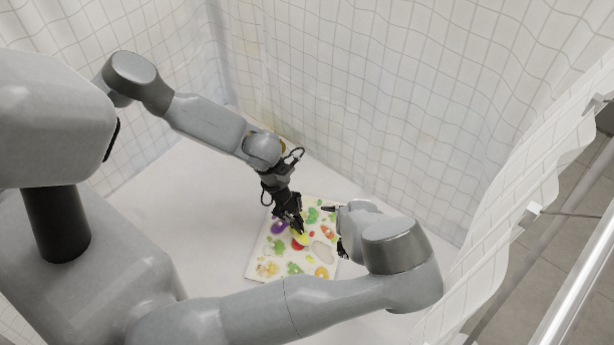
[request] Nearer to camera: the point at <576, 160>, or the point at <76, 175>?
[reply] The point at <76, 175>
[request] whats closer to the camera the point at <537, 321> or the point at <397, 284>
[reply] The point at <397, 284>
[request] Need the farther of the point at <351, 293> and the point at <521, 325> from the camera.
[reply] The point at <521, 325>
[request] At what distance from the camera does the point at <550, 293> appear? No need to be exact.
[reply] 7 ft
